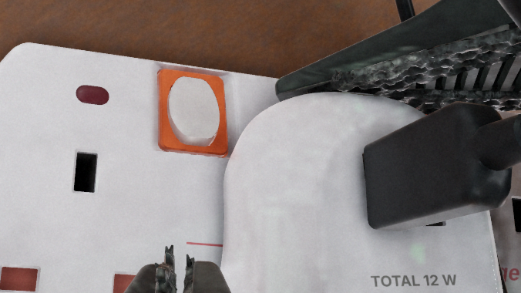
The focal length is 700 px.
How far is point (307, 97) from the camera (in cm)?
14.2
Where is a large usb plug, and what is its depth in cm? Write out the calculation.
Location: (470, 173)
Endpoints: (442, 108), (467, 215)
Apparent size = sqrt((467 - 442)**2 + (215 - 108)**2) = 110 px
Actual size ~ 1.6 cm
Depth = focal length * actual size / apparent size = 700 * 1.6 / 110 = 10.2 cm
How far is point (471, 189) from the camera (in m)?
0.10
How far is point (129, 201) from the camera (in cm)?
14.5
